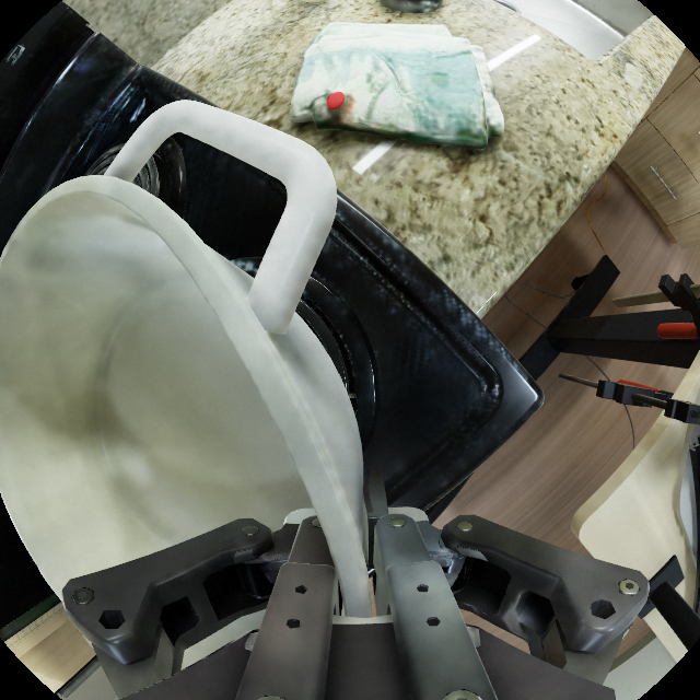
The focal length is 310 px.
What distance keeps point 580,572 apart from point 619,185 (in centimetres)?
163.0

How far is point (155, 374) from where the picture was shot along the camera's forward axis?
181 mm

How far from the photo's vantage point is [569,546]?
1003mm

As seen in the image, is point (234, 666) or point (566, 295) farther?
point (566, 295)

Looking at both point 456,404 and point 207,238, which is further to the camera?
point 207,238

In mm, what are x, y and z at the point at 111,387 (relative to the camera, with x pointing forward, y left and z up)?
(191, 184, -29)

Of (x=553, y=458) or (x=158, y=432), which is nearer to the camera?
(x=158, y=432)

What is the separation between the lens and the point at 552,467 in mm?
1015

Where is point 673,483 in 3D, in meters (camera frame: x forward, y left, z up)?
(0.166, -0.317, -0.132)

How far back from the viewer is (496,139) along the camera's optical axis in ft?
0.71

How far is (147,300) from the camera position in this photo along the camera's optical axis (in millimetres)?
177

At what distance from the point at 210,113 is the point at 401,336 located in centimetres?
16.1

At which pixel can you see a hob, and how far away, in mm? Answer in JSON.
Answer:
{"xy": [455, 430], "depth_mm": 190}

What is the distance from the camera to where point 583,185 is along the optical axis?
0.20 m

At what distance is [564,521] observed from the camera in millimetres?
1007

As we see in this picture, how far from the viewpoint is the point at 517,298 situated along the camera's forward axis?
101.4 cm

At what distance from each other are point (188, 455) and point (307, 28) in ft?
1.56

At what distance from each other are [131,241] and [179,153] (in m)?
0.17
